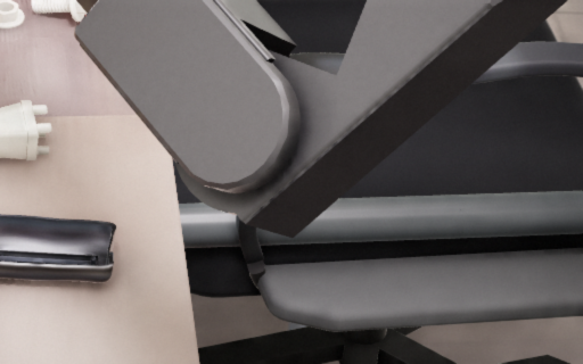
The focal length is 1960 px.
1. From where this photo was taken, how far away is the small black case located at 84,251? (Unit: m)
1.47 metres
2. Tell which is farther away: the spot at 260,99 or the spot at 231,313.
The spot at 231,313
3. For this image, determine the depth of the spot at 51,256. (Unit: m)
1.46 metres
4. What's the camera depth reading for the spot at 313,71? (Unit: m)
1.15 metres
